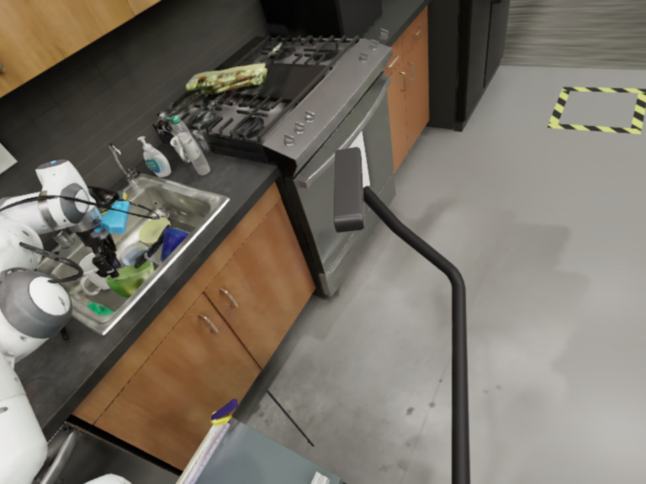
[request] How much distance separates the camera from the cabinet door at pixel [281, 273]?
[reply] Depth: 5.3 feet.
[request] In this photo, does the clear dish soap bottle at pixel [179, 127] lie less than 3 feet from the point the shot was taken from?
[reply] no
[request] Where along the depth axis is the spot at pixel [87, 391], counting from the camera?
[reply] The spot at pixel [87, 391] sits about 3.1 feet away.
[request] Give the depth of the spot at pixel [287, 76] relative to the camera.
[reply] The depth is 5.2 feet.
[request] depth from camera for the spot at pixel [468, 246]
[reply] I'd say 6.7 feet.
[request] For this image, is the spot at pixel [9, 360] less than 4 feet away from the camera?
[reply] yes
